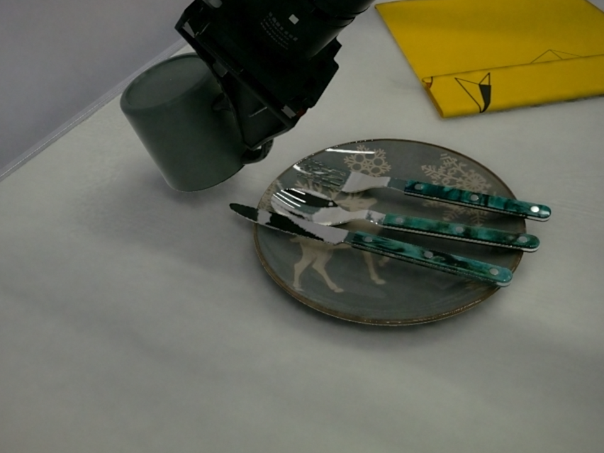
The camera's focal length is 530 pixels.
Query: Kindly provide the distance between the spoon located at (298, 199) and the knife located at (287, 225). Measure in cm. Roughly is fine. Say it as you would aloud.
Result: four centimetres
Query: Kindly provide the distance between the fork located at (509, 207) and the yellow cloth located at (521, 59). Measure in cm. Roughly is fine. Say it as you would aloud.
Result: thirty centimetres
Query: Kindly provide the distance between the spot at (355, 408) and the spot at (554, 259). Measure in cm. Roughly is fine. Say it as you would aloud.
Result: twenty centimetres
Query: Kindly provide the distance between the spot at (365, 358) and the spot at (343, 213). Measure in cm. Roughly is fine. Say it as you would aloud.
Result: thirteen centimetres
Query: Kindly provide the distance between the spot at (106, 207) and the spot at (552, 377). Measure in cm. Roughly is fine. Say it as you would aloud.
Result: forty centimetres
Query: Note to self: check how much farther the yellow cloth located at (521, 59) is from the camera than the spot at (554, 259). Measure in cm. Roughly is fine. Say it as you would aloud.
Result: twenty-two centimetres
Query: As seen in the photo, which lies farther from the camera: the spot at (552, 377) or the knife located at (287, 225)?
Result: the knife located at (287, 225)
